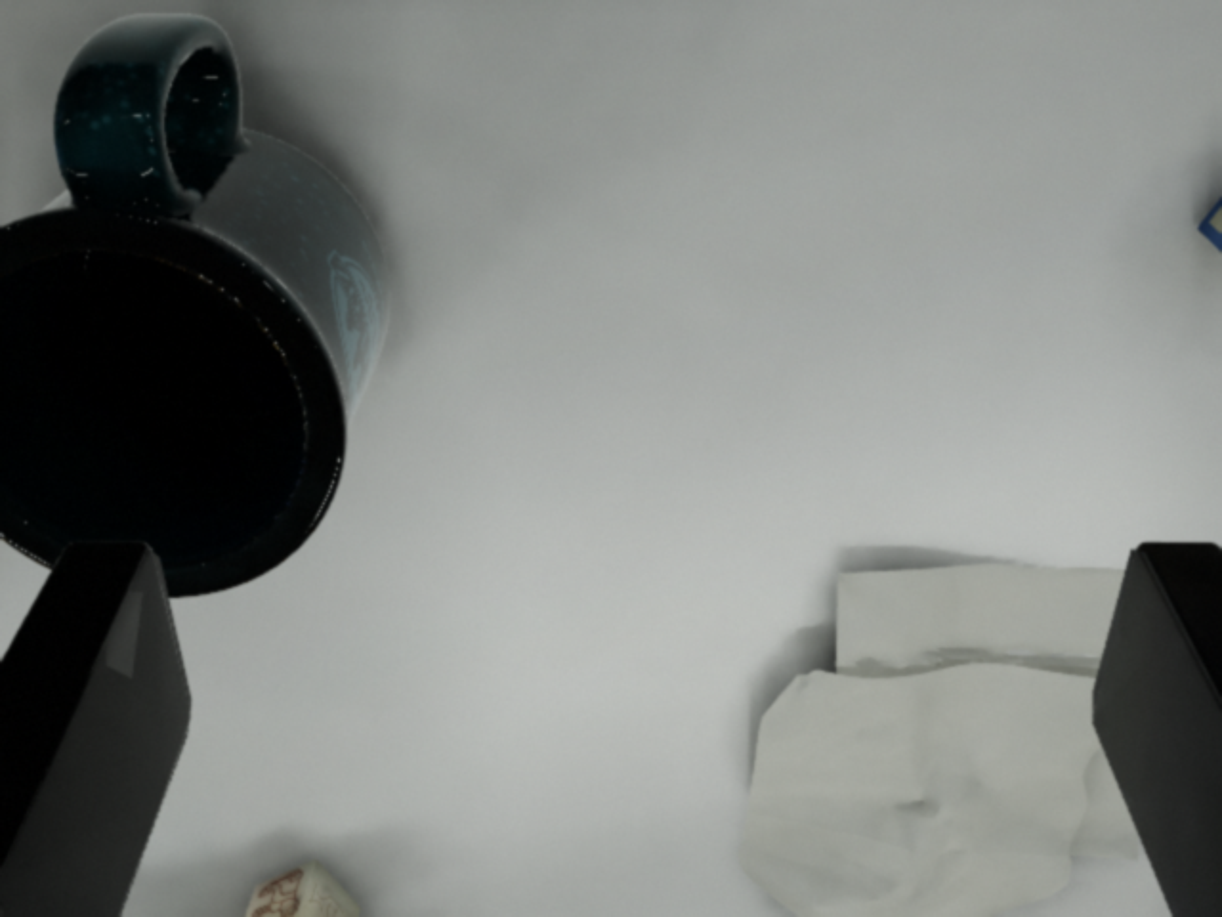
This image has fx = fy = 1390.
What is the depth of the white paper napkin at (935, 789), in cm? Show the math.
Real size ≈ 11.6 cm
Edge pixels: (750, 789), (1084, 789)
Apparent size = 1084 − 750 = 334 px
Distance = focal length × real size / apparent size = 1390 × 11.6 / 334 = 48.3 cm
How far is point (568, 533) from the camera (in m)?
0.45
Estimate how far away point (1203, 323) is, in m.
0.41
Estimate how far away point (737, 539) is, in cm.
45.0
